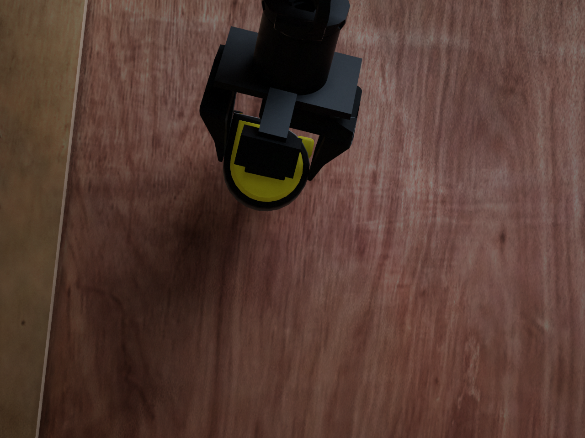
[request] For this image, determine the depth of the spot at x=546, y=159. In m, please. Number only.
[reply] 1.161
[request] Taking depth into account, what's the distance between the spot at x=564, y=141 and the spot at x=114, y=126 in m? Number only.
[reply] 0.370
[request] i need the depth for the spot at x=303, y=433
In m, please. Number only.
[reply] 1.134
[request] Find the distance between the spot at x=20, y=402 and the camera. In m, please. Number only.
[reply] 1.109
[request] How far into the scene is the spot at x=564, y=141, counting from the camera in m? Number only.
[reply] 1.162
